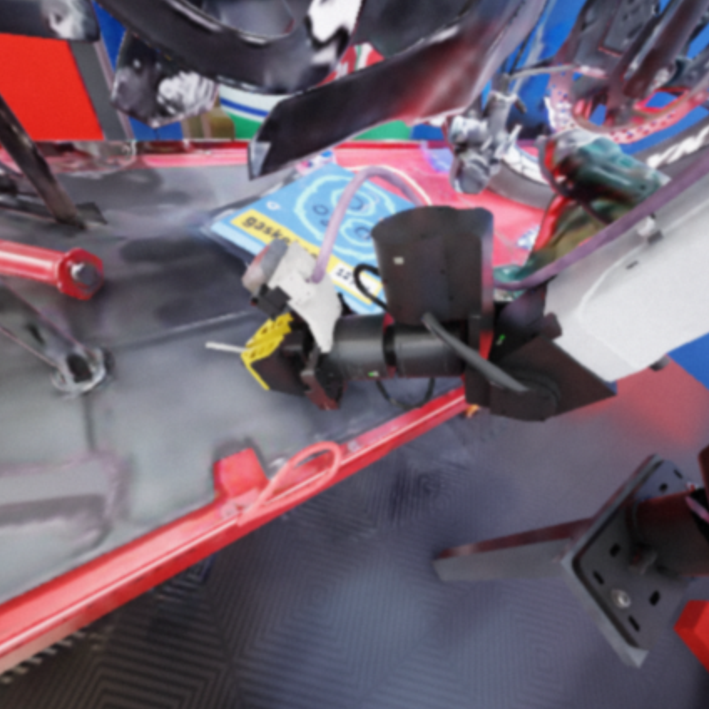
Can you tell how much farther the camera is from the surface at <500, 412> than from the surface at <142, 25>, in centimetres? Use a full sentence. The surface at <500, 412> is farther from the camera than the surface at <142, 25> by 8 cm.
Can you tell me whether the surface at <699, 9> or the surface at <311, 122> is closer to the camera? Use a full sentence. Between the surface at <311, 122> and the surface at <699, 9>, the nearer to the camera turns out to be the surface at <311, 122>.
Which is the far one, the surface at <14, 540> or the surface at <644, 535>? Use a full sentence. Given the surface at <14, 540> and the surface at <644, 535>, the farther one from the lens is the surface at <644, 535>.
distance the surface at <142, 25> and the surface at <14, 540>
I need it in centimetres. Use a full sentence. The distance of the surface at <142, 25> from the surface at <14, 540> is about 31 cm.
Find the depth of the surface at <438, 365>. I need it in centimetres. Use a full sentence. In camera coordinates, the surface at <438, 365> has a depth of 23 cm.
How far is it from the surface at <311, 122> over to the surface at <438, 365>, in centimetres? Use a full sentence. The distance from the surface at <311, 122> to the surface at <438, 365> is 18 cm.
